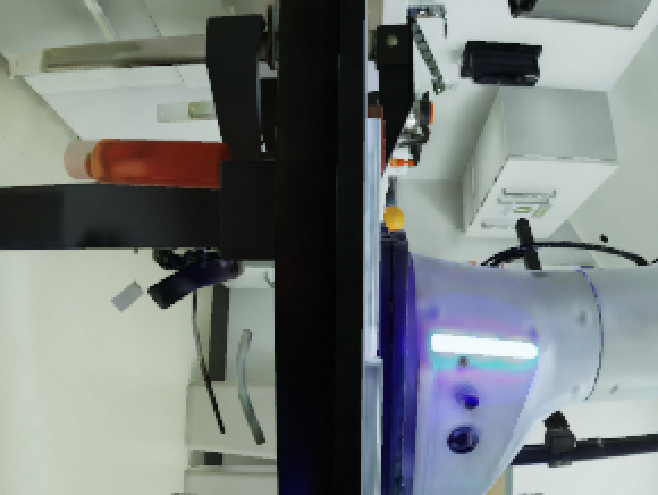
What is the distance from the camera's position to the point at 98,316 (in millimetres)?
1673

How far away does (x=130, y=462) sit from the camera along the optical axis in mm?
1868

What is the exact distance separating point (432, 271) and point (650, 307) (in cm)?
17.1

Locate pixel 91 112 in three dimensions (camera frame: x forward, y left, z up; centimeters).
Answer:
(125.5, 53.8, 30.4)

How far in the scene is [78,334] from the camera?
5.034 ft

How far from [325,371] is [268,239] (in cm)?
10.1

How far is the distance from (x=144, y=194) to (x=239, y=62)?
0.412 ft

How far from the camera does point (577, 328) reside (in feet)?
1.314

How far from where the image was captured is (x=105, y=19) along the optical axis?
0.888m

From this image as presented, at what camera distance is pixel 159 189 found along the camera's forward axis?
16.56 inches

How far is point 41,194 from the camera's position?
16.71 inches

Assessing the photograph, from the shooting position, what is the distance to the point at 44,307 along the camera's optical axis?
53.09 inches

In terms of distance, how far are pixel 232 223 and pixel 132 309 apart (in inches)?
71.59

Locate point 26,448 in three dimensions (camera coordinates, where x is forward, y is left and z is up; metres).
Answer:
(1.220, 0.711, -0.468)

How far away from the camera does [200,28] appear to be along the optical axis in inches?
37.18

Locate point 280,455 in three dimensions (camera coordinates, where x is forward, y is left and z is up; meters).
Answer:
(0.169, 0.015, -0.061)

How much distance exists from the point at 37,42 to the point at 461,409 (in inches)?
38.93
